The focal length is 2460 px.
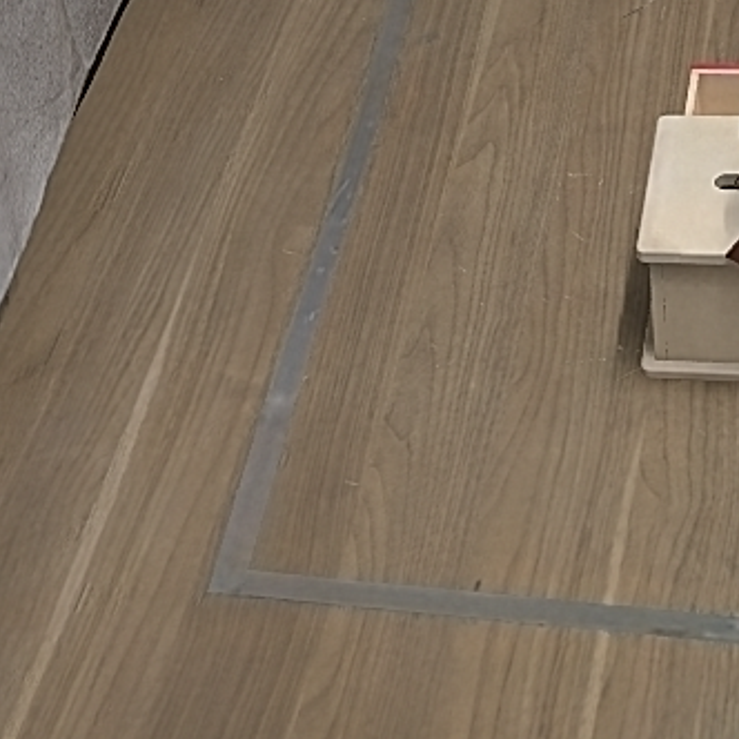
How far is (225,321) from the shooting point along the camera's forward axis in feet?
5.81

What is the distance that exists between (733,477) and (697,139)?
0.24 metres

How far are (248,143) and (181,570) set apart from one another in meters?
0.46

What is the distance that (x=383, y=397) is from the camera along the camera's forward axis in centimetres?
169.2

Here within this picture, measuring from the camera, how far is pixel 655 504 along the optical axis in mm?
1589

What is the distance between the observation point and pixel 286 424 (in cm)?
168.3

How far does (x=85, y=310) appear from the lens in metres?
1.80

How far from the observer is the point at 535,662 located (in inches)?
59.09

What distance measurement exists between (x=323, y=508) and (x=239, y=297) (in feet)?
0.77

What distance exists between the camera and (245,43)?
203.7 cm

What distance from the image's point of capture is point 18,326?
179.4cm

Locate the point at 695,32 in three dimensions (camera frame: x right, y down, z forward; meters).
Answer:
(0.260, -0.269, 1.974)

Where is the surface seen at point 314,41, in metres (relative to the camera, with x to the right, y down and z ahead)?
(-0.045, -0.271, 2.028)

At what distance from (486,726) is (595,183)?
0.52 meters

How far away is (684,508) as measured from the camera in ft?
5.19

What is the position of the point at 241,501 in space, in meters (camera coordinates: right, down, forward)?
(-0.085, 0.087, 1.631)
